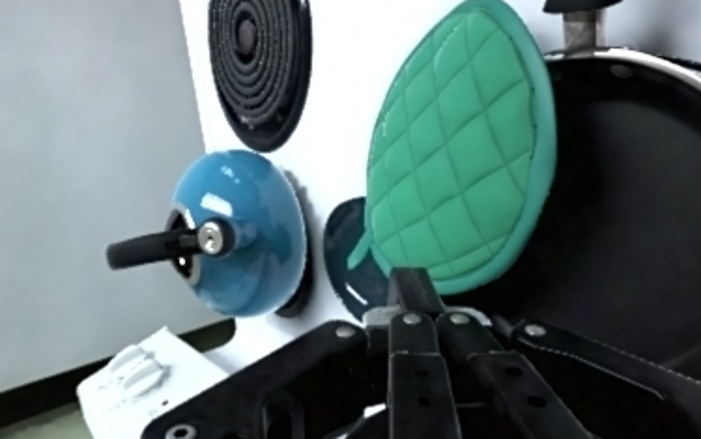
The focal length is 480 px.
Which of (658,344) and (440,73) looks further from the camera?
(440,73)

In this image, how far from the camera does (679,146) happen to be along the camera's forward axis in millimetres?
249

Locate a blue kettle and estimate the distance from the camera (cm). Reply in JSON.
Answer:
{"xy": [260, 266], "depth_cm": 48.7}

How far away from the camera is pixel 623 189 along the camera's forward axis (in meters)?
0.271

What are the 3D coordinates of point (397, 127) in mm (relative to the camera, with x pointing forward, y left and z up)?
(363, -34, 66)

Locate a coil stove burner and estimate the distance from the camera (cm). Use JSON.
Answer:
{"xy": [225, 30], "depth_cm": 60.3}

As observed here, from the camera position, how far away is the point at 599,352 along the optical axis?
0.370 ft

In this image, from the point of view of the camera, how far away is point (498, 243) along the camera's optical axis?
27.6cm

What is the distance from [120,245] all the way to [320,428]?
408 mm

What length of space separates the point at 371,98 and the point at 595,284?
0.808 ft

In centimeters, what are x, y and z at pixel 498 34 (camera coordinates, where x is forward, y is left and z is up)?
(27.2, -8.0, 10.0)

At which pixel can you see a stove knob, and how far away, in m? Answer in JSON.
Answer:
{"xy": [139, 383], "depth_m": 0.551}

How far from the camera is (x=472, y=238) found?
289mm

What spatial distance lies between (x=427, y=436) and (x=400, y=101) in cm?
31.8

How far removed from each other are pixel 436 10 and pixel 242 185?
0.245 meters

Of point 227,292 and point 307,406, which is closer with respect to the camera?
point 307,406

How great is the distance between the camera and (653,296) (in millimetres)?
264

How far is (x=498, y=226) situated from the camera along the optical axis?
0.272 metres

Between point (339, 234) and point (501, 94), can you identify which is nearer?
point (501, 94)

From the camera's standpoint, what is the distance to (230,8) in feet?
1.909
